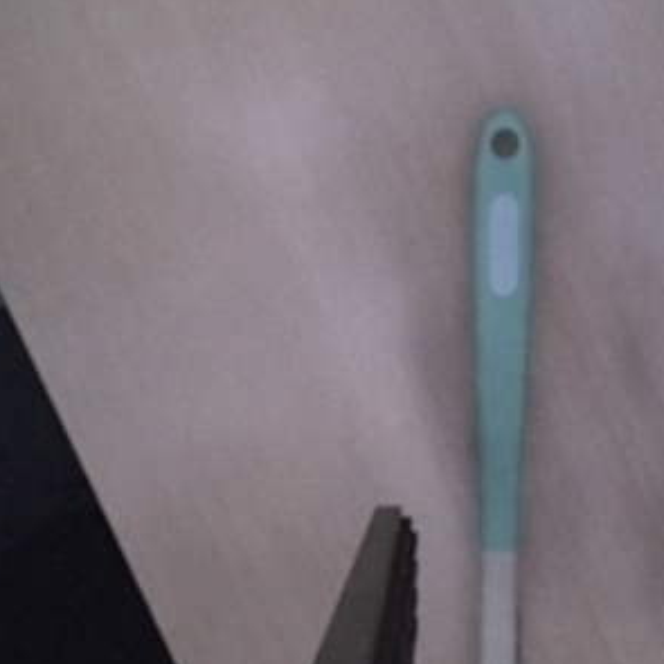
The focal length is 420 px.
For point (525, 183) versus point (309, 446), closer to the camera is point (525, 183).
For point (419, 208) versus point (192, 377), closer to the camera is point (419, 208).
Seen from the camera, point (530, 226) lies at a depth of 0.088 m.
